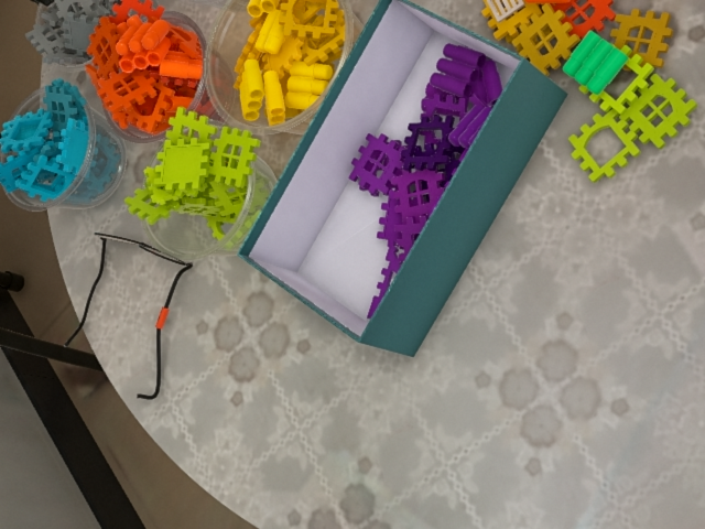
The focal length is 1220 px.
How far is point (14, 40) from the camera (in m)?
2.64
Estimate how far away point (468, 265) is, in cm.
112.4
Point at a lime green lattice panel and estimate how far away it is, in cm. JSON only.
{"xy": [218, 162], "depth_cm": 118.4}
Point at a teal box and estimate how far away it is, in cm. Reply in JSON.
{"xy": [336, 271], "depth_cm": 119.5}
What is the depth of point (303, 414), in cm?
118.7
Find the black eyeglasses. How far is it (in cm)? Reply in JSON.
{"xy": [164, 310], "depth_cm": 127.2}
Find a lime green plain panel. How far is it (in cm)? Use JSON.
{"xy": [174, 164], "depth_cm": 119.5}
